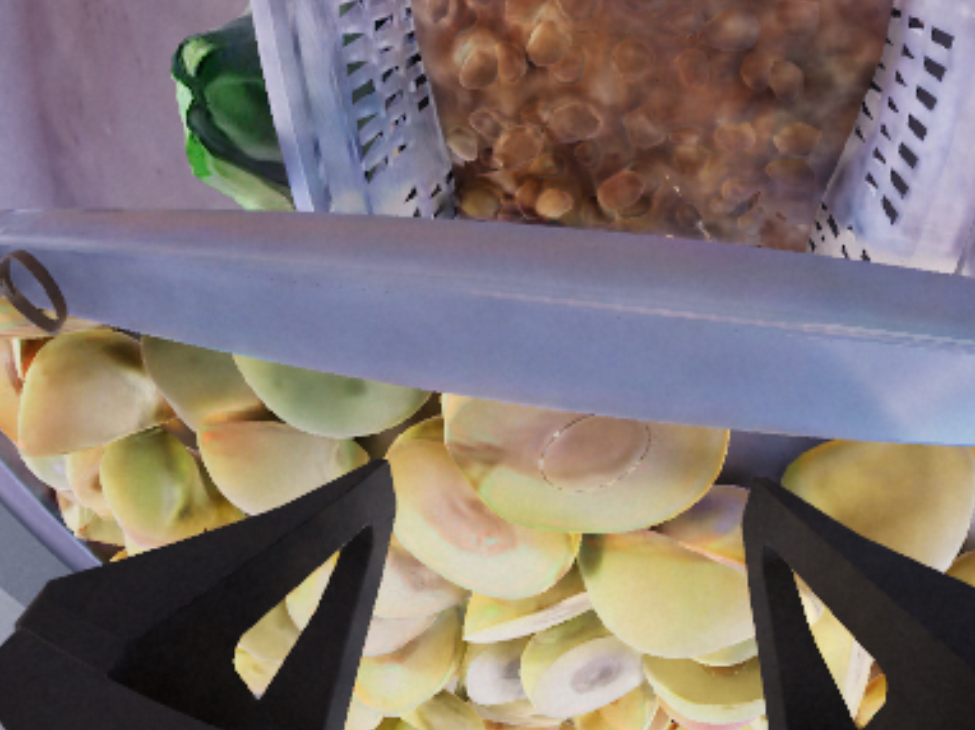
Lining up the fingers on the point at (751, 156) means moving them 4.7 inches to the right and 1.5 inches up.
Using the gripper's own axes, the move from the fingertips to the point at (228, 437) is 4.1 inches to the left, 0.5 inches down and 1.1 inches forward.
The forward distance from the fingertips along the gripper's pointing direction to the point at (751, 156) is 11.9 inches.
